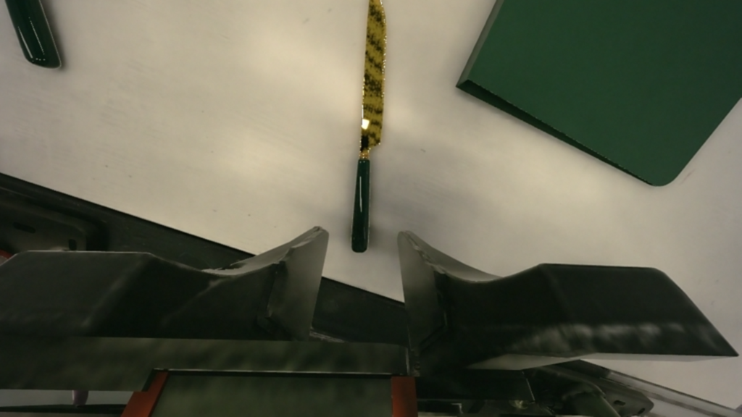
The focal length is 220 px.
Is the knife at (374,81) still farther away than 20 cm along the line the tool tip is pointing? -> Nope.
From the wrist camera view, how far is the spot at (472,189) from the fingertips? -> 11.2 cm.
How far apart sideways are the gripper tips and the knife, and in what direction? -> Right: 0.6 cm.
Distance the end effector must still advance to draw level with the spot at (290,94)? -> 9.1 cm.
How far left or right of the fingertips is the spot at (290,94)? -> Left: 5.8 cm.
